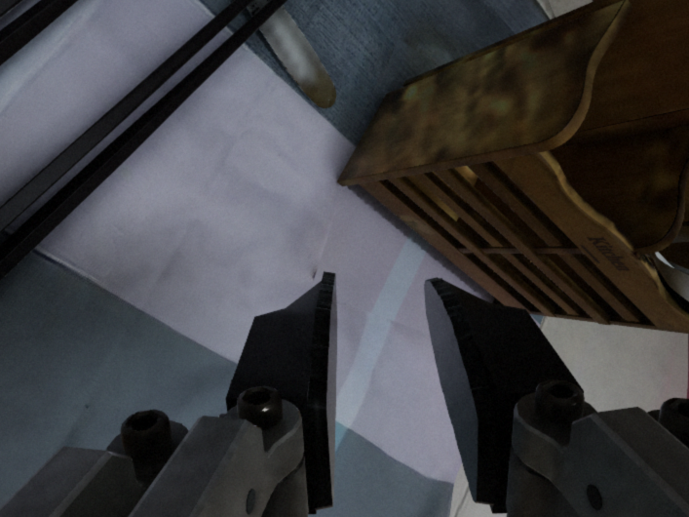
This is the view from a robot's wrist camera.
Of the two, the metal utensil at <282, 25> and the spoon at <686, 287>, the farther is the metal utensil.
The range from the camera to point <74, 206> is 22.0cm.
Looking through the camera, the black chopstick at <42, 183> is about 21.2cm away.
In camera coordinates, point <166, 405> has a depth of 24.3cm.
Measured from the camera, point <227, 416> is 7.0cm away.
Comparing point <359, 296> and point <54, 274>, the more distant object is point <359, 296>.
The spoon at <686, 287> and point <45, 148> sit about 26.3cm from each other.
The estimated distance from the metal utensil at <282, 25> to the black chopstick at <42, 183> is 13.5cm.
